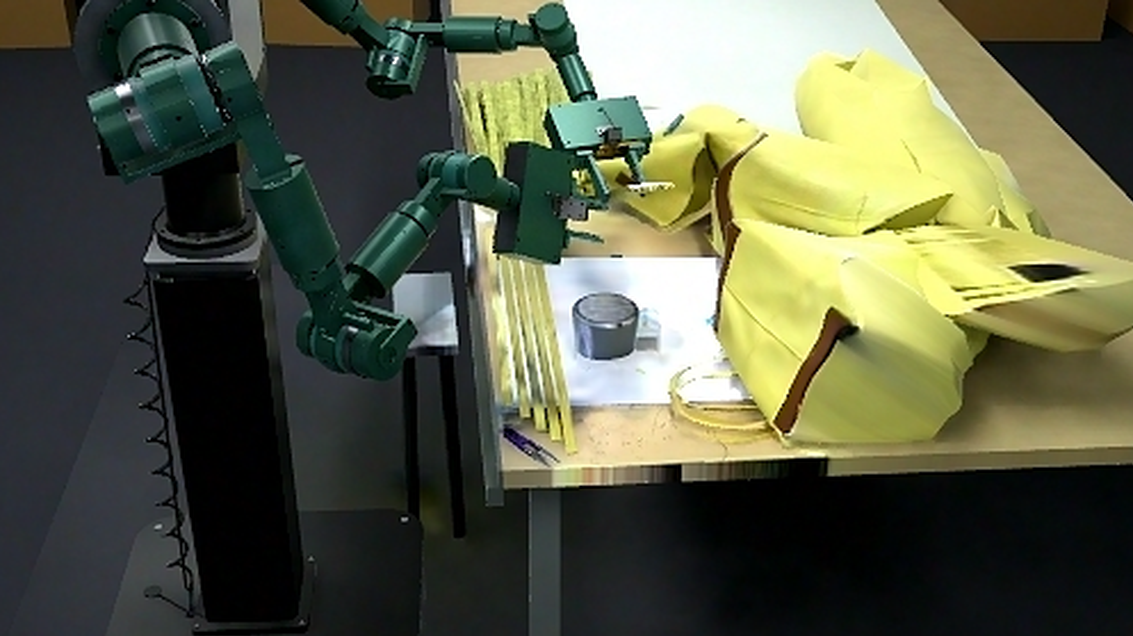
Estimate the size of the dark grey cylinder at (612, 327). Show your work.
Real size ≈ 13.5 cm
Edges: (572, 327), (660, 327)
Size in the image = 660 - 572 = 88 px
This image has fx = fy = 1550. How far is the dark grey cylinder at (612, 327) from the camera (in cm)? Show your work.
Distance from the camera = focal length × real size / size in the image = 1550 × 13.5 / 88 = 237.8 cm
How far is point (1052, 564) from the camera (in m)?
3.165
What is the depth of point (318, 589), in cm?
246.4
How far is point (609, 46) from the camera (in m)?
3.567
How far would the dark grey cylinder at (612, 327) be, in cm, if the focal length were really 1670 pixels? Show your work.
Distance from the camera = focal length × real size / size in the image = 1670 × 13.5 / 88 = 256.2 cm
